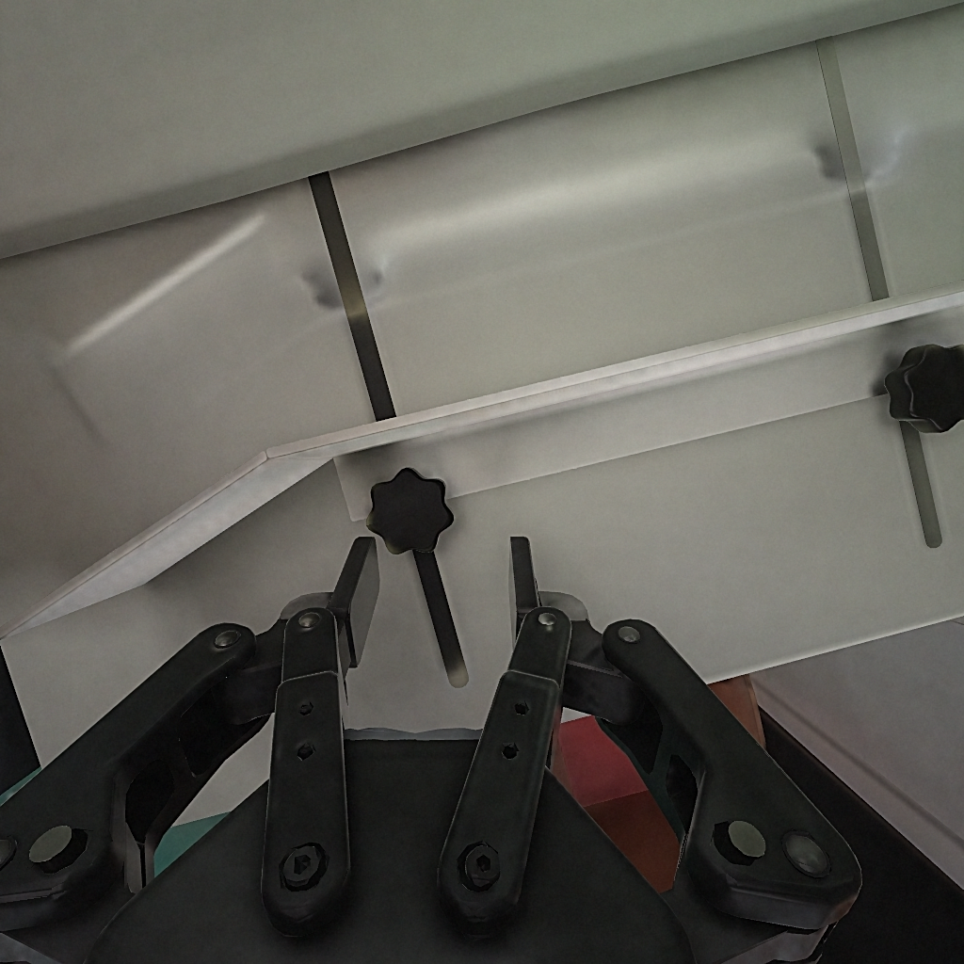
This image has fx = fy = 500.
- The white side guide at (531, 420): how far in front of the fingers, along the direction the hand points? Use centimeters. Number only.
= 4.6
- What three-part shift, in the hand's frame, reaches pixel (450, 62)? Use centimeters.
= 0.2 to the right; 15.1 up; 8.0 forward
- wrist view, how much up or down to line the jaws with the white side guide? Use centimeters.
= 3.2 up
